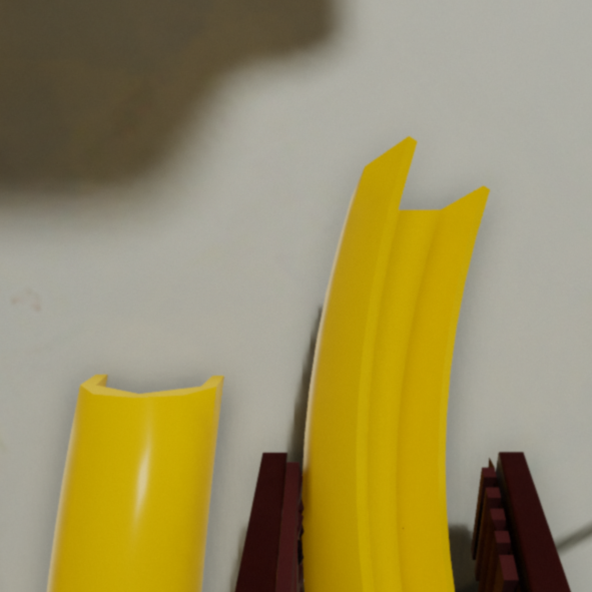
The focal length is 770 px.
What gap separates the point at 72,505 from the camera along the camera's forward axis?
13.2 centimetres

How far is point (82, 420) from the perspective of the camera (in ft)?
0.460

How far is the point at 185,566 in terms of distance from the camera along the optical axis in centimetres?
13.1

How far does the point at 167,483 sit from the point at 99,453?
1.3 cm

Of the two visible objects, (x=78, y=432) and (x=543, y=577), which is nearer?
(x=543, y=577)

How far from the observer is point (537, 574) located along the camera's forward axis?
104 mm

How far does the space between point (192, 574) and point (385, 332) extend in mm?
52

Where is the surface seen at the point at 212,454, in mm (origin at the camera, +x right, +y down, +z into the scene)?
(-15, 29, 145)

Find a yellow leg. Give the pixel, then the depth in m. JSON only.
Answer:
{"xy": [379, 378], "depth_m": 0.136}

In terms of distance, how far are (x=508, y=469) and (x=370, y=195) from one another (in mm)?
48

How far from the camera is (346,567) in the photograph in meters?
0.110

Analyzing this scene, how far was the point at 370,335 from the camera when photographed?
4.65 inches

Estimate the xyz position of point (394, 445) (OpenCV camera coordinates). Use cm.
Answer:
(1.7, 2.6, 13.4)

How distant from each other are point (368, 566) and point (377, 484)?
0.023m

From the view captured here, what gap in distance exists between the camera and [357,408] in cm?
11.5

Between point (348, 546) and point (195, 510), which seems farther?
point (195, 510)

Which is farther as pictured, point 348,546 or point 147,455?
point 147,455

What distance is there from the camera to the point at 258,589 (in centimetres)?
10.5
